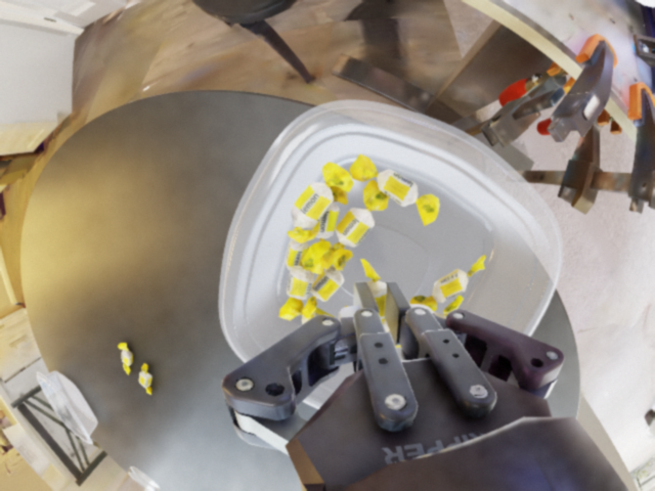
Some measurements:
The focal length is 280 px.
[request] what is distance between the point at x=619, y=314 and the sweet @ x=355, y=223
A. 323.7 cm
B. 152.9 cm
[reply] B
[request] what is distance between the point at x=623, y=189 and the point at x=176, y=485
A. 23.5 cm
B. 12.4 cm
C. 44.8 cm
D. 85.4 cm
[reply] D
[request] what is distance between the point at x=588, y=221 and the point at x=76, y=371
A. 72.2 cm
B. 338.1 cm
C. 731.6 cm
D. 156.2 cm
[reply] D
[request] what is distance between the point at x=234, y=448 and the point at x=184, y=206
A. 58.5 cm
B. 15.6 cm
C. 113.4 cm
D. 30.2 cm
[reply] D
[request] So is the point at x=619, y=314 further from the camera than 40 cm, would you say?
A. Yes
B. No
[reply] A
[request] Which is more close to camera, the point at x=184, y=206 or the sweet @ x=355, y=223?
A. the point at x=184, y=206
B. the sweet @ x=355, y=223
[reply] B
